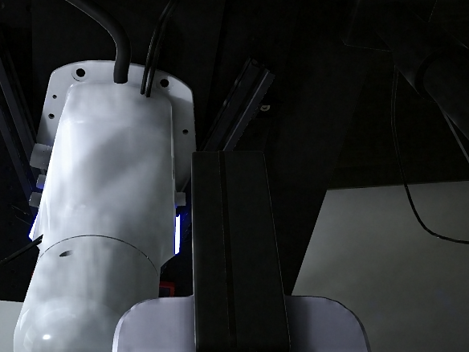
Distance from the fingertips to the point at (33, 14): 43.6 cm.
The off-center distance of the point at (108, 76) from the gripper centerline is 8.4 cm to the left.
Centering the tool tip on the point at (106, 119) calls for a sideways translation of 8.0 cm to the left.
